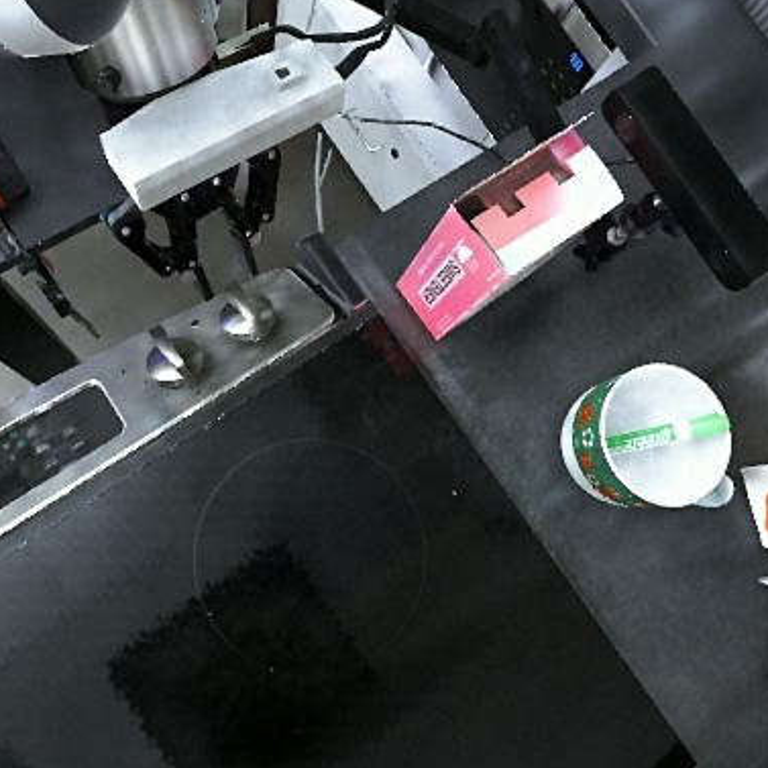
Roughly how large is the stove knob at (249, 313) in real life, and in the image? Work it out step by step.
Real span ≈ 5.1 cm
Endpoints: (222, 309), (274, 317)
Span in pixels = √((274 − 222)² + (317 − 309)²) = 53 px
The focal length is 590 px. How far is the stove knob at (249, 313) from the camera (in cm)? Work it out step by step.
Distance = focal length × real span / span in pixels = 590 × 5.1 / 53 = 56.8 cm
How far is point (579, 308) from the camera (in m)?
0.59
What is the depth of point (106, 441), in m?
0.52
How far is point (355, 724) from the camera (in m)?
0.50
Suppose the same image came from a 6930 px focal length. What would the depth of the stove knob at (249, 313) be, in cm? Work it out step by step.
Distance = focal length × real span / span in pixels = 6930 × 5.1 / 53 = 666.8 cm
